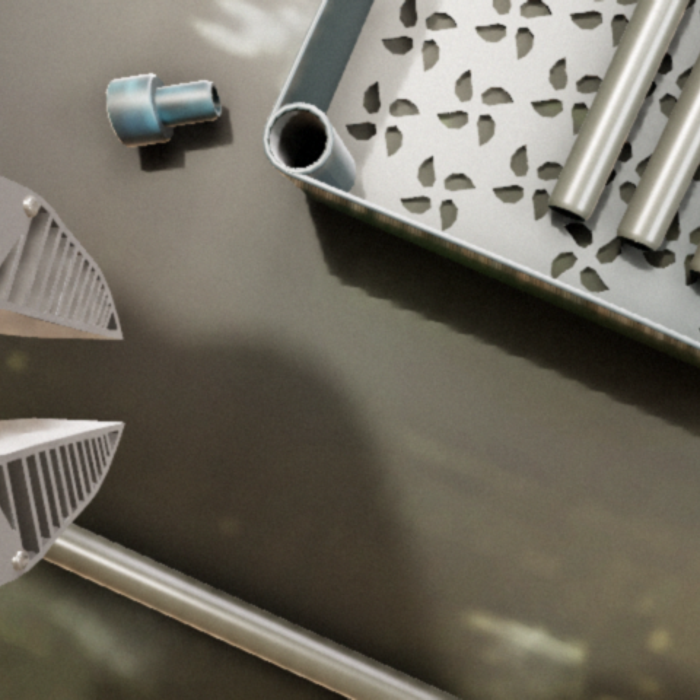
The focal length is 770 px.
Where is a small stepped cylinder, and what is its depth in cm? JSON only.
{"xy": [137, 96], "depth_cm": 22.7}
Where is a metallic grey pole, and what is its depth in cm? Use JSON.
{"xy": [142, 586], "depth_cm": 24.3}
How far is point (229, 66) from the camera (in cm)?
24.5
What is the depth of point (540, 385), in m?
0.241
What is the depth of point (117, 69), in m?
0.248
